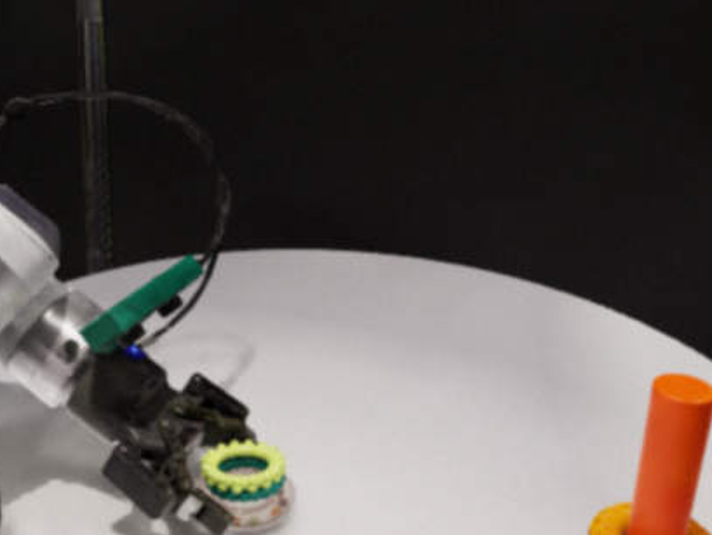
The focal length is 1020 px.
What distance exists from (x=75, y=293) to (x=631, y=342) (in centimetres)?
64.1

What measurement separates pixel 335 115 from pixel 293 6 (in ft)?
0.701

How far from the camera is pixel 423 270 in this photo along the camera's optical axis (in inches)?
51.73

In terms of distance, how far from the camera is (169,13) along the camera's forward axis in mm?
1633

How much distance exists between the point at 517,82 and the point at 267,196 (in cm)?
53.2

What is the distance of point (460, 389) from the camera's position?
104.4cm

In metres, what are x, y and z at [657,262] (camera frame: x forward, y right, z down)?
(2.267, 0.660, -0.012)

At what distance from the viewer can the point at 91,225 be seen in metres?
1.744

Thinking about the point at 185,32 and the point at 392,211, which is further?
the point at 392,211

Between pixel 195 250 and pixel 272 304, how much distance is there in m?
0.648

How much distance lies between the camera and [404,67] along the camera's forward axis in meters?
1.839

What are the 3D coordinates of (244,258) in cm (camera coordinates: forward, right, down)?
(131.6, -14.5, -1.1)

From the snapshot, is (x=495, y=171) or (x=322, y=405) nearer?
(x=322, y=405)

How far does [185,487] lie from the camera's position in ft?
2.532

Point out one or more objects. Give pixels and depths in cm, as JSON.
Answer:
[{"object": "ring stacking rack", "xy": [672, 462], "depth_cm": 68.3}, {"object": "clear ring", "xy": [249, 511], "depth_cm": 78.6}]

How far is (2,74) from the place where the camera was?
1561 mm

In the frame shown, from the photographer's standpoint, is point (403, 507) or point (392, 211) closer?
point (403, 507)

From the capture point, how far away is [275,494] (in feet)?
2.633
